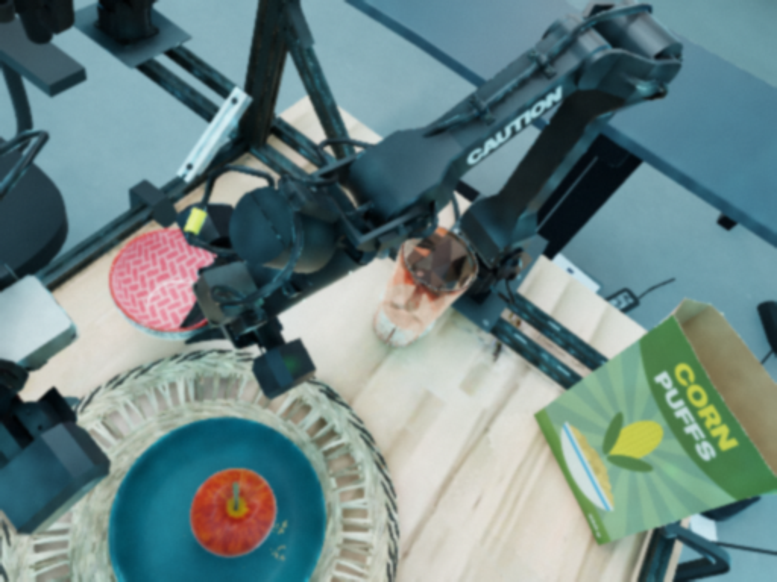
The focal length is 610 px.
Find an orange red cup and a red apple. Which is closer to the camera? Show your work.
Orange red cup: pixel (433, 264), depth ~ 73.1 cm
Red apple: pixel (239, 503), depth ~ 54.1 cm
Depths: 54.1 < 73.1
Answer: red apple
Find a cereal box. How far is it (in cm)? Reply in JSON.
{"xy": [648, 444], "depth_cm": 61.7}
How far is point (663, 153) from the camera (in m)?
1.186
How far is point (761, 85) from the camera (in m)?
1.464
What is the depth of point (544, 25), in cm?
142.4
